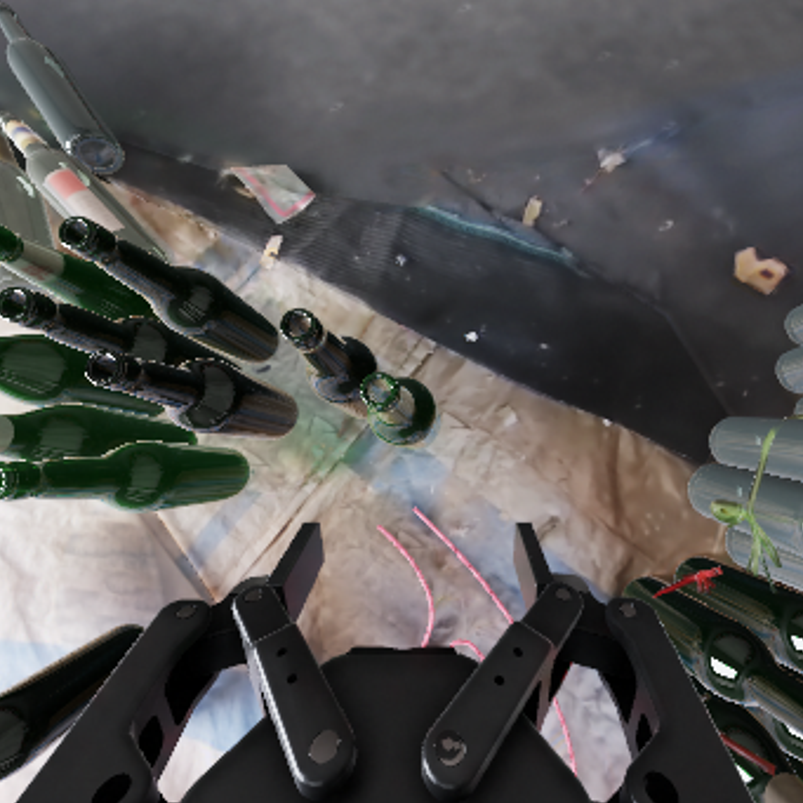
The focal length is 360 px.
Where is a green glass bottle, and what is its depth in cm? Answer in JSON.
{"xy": [420, 427], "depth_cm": 34.0}
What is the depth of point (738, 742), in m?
0.293
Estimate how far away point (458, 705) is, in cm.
8.1
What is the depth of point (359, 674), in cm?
9.4
